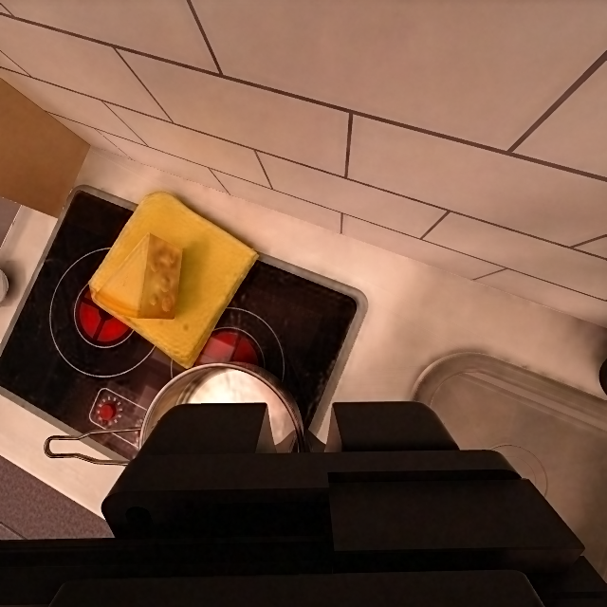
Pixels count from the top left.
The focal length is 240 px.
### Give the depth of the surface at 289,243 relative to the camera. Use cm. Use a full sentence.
Looking through the camera, the surface at 289,243 is about 19.3 cm away.

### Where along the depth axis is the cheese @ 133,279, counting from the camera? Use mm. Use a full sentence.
Measured from the camera, the cheese @ 133,279 is 154 mm away.

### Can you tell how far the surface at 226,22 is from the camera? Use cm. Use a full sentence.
From the lens, the surface at 226,22 is about 6.9 cm away.

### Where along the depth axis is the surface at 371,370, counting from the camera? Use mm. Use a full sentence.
The z-distance from the camera to the surface at 371,370 is 178 mm.

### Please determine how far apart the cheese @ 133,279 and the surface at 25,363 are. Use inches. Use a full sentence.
Taking depth into account, the cheese @ 133,279 and the surface at 25,363 are 6.1 in apart.

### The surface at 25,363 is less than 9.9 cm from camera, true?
No.

